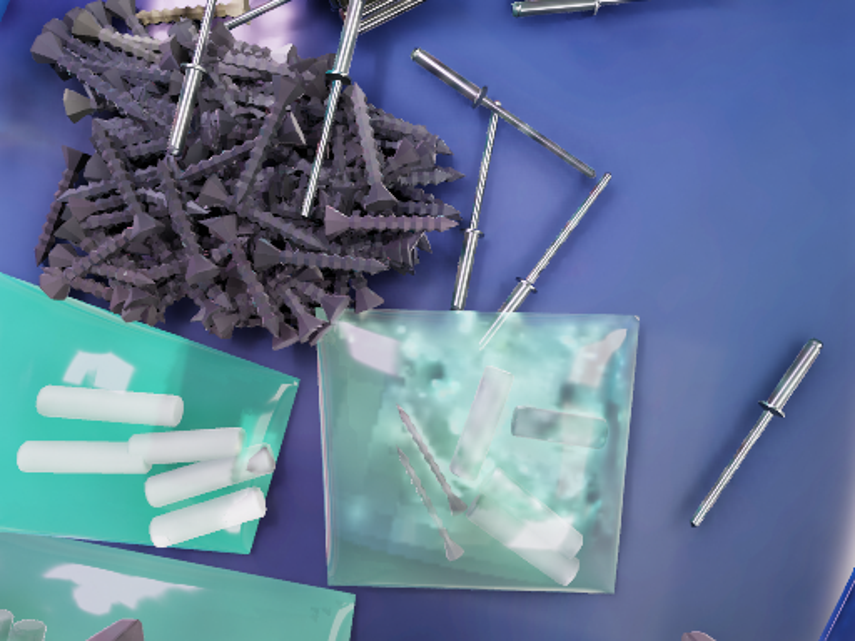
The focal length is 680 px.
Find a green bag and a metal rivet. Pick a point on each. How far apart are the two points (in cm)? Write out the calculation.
Green bag: at (496, 444), depth ≈ 13.5 cm
Metal rivet: at (775, 404), depth ≈ 14.5 cm
Gap across the image ≈ 6.1 cm
Depth gap = 14.5 - 13.5 = 1.0 cm
Distance = √(gap across the image² + depth gap²) = √(6.1² + 1.0²) = 6.2 cm
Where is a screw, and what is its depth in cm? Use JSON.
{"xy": [226, 227], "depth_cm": 13.8}
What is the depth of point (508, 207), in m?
0.15
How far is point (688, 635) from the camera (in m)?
0.10
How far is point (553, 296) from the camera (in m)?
0.15
